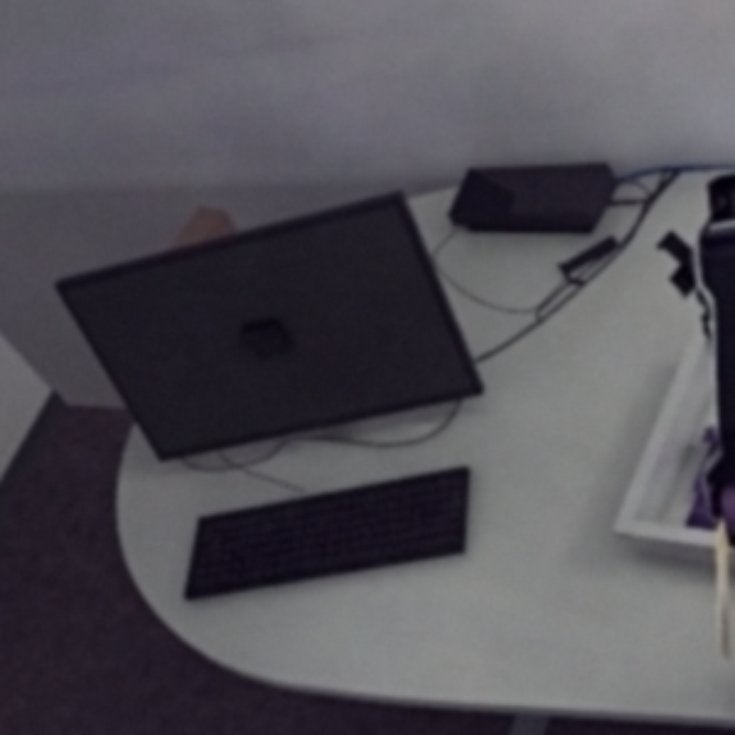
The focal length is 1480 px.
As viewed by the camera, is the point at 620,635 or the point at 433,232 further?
the point at 433,232

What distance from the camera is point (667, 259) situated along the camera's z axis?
226.4 centimetres

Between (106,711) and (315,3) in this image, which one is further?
(106,711)

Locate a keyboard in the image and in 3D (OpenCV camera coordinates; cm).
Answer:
(249, 554), at (-17.5, 27.7, 219.9)

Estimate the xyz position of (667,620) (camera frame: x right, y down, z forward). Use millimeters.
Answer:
(382, 322, 1848)

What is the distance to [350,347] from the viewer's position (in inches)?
85.42

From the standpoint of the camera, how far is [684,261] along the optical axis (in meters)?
1.634

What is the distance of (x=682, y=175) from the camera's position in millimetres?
2370

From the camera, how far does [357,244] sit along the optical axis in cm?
206.6

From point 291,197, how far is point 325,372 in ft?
2.296

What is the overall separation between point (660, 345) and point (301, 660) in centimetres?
69.1

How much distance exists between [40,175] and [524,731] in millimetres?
1467

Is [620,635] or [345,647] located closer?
[620,635]

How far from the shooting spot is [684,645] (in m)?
1.814

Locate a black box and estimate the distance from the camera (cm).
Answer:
(571, 185), 238.7 cm

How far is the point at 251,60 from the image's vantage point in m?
2.560

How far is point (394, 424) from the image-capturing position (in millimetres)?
2279

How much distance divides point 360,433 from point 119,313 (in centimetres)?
40.2

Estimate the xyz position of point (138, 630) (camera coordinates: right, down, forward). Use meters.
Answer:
(-0.503, 0.579, 3.264)
